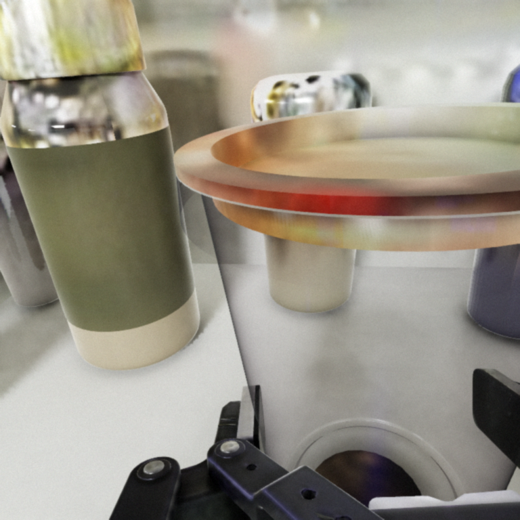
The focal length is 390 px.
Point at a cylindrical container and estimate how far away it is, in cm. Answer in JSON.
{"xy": [86, 169], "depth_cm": 16.9}
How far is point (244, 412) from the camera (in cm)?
12.4
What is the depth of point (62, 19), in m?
0.151
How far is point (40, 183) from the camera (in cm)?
17.3
